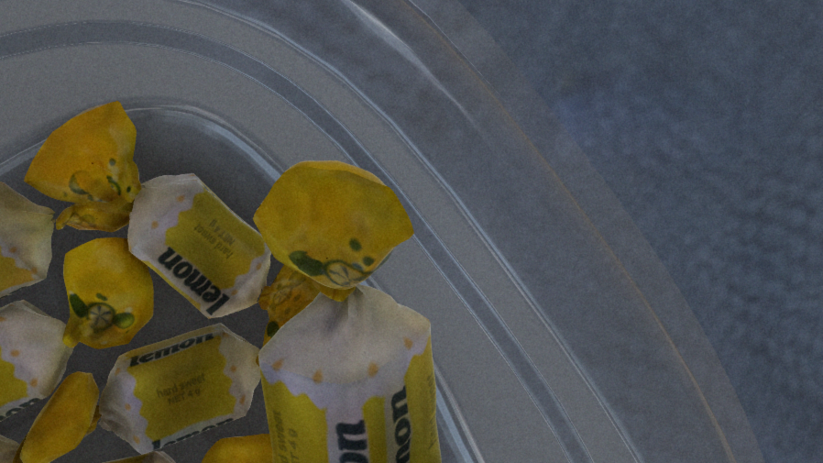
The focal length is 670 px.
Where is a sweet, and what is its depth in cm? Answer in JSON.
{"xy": [331, 452], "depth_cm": 5.9}
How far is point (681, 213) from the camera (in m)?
0.127
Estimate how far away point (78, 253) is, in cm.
9.8
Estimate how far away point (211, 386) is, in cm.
10.2
